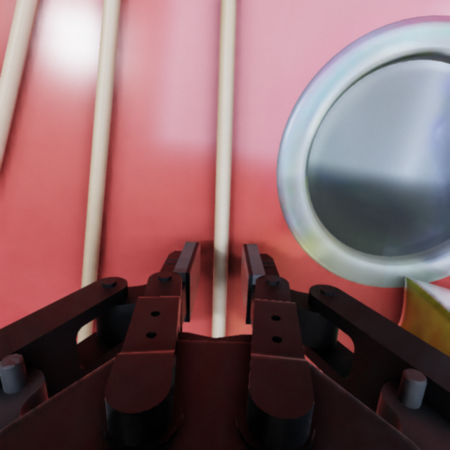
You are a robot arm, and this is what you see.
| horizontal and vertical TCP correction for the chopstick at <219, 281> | left by 0.1 centimetres, then down by 1.1 centimetres |
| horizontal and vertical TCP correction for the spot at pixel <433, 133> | right by 10.1 centimetres, then up by 6.2 centimetres |
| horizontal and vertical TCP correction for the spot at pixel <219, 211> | left by 0.0 centimetres, then up by 2.6 centimetres |
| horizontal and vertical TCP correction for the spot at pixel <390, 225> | right by 8.8 centimetres, then up by 1.6 centimetres |
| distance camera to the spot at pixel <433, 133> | 15.2 centimetres |
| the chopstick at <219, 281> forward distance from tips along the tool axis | 0.5 centimetres |
